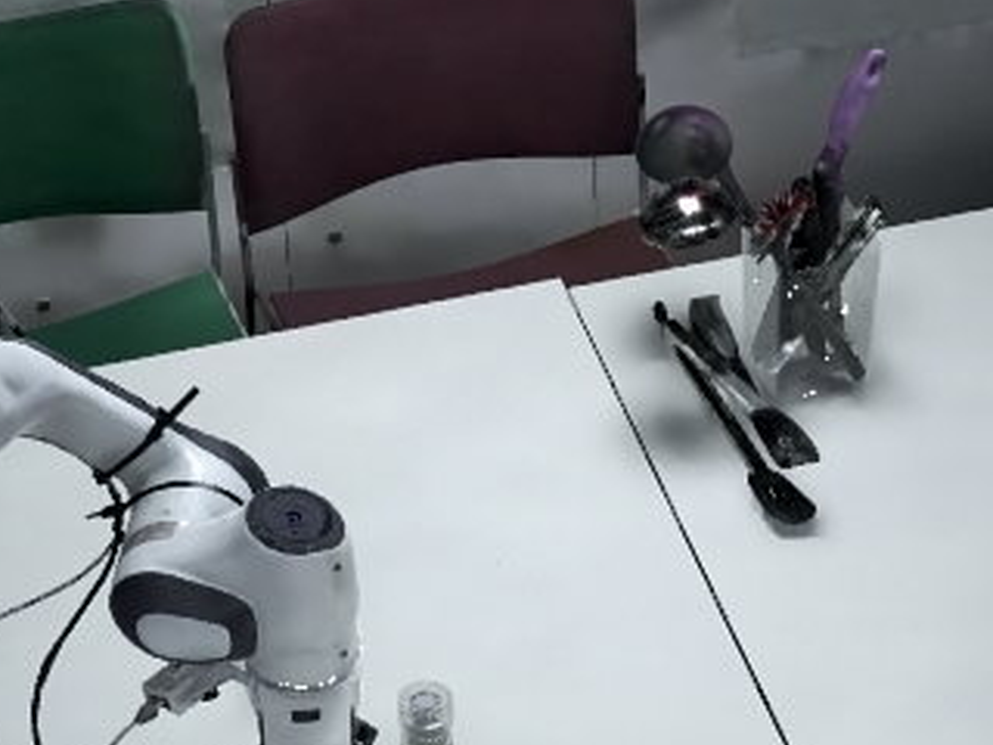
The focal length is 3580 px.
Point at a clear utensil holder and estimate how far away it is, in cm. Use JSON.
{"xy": [789, 318], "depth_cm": 334.0}
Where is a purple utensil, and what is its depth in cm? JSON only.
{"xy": [858, 103], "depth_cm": 332.5}
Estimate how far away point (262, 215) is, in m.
4.034
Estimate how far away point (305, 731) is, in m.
2.591
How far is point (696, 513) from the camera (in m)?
3.317
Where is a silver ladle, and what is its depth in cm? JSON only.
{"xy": [693, 206], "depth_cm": 321.6}
